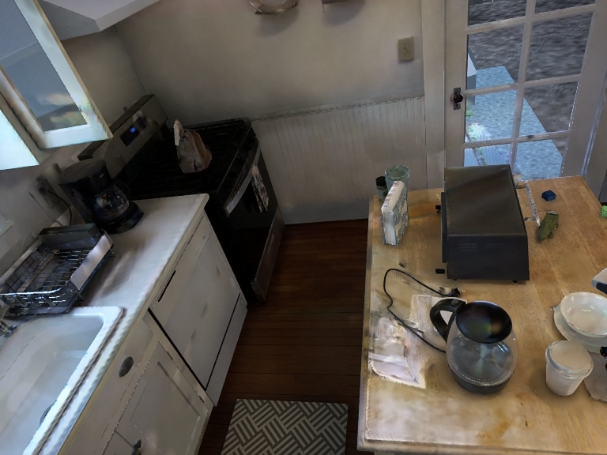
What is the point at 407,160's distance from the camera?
8.803 ft

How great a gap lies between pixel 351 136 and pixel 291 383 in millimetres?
1554

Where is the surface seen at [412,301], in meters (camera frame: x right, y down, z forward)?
(0.336, 0.227, 1.239)

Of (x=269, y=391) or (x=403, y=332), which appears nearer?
(x=403, y=332)

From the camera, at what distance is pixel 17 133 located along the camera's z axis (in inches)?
55.89

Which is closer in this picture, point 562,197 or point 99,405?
point 99,405

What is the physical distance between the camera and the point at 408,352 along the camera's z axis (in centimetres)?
110.9

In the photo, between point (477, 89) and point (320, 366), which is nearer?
point (320, 366)

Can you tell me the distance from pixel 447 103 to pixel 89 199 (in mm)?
2021

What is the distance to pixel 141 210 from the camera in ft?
6.543

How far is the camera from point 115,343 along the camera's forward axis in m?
1.366

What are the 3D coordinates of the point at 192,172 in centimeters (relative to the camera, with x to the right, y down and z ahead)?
(-59.6, -29.5, 216.6)

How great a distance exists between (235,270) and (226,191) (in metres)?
0.513

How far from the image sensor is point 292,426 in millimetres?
1936

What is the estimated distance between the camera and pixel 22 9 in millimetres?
1182

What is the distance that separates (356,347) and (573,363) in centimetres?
141.3

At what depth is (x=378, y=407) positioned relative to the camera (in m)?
1.011

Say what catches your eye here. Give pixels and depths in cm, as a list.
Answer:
- glass electric kettle [482,334]: 86.8 cm
- coffee maker [77,175]: 174.7 cm
- dish rack [83,263]: 157.1 cm
- coffee carafe [106,208]: 184.1 cm
- white cup [560,387]: 91.6 cm
- dark grey toaster oven [490,231]: 111.2 cm
